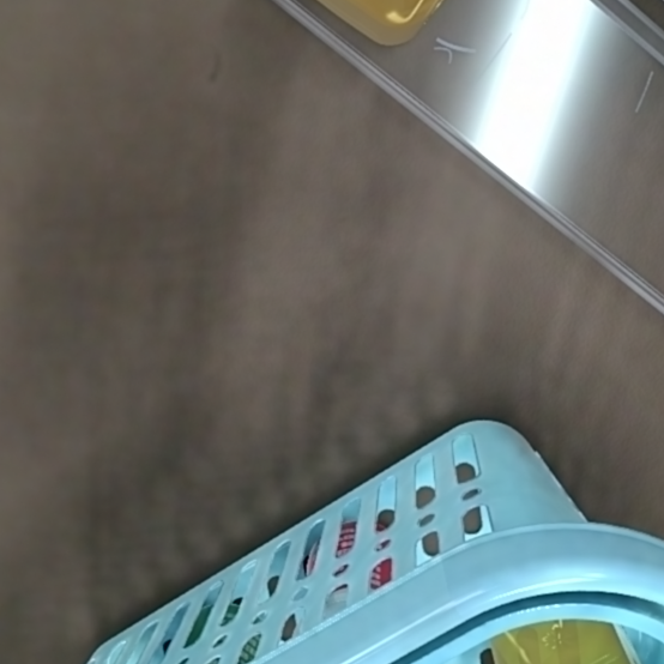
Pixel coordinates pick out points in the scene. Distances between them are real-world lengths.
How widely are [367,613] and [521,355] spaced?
186 mm

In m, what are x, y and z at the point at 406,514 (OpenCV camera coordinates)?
(0.029, 0.071, 0.328)

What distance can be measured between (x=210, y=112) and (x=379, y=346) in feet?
0.42

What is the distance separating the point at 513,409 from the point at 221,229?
0.16 m

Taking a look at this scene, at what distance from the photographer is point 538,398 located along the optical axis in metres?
0.39

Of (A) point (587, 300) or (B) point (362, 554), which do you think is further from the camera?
(A) point (587, 300)

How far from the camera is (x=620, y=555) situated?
213mm

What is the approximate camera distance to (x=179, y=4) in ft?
1.14

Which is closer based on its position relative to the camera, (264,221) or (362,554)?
(362,554)

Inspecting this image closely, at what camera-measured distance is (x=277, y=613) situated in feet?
1.05

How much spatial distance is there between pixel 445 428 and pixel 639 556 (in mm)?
184

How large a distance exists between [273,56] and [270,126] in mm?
29

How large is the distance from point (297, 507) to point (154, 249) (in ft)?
0.46

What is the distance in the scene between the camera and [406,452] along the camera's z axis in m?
0.40

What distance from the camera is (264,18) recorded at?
34.8 centimetres

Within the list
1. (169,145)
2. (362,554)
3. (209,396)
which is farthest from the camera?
(209,396)

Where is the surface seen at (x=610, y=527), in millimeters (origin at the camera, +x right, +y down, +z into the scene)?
(75, 53, 225)

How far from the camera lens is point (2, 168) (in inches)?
14.57

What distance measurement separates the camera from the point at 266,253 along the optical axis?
0.38 metres

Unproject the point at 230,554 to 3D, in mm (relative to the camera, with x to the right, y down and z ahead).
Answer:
(-50, 110, 419)

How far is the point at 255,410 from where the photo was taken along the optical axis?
397 mm

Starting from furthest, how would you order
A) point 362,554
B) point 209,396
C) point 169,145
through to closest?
point 209,396 → point 169,145 → point 362,554

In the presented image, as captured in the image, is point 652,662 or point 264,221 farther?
point 652,662
